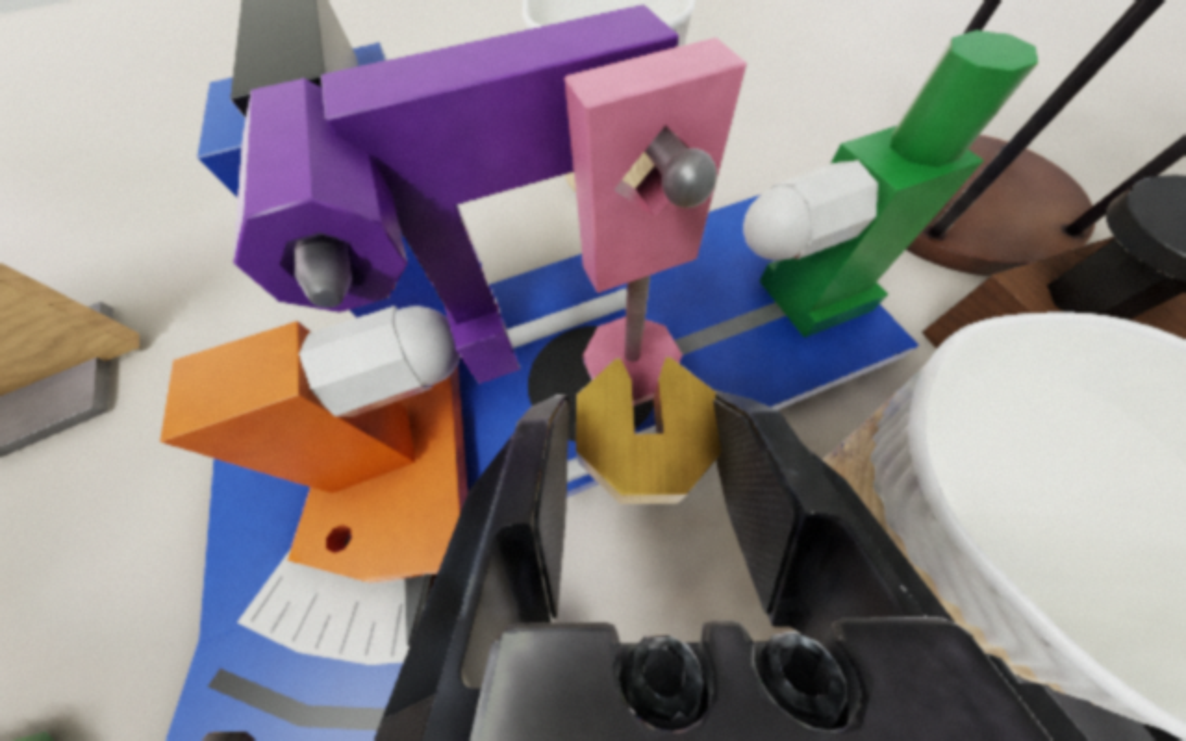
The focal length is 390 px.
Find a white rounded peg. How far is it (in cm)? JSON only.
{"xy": [414, 352], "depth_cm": 9.4}
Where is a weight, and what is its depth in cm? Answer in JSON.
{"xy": [614, 439], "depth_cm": 9.5}
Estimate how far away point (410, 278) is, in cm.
12.5
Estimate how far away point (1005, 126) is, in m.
0.242
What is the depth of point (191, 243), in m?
0.230
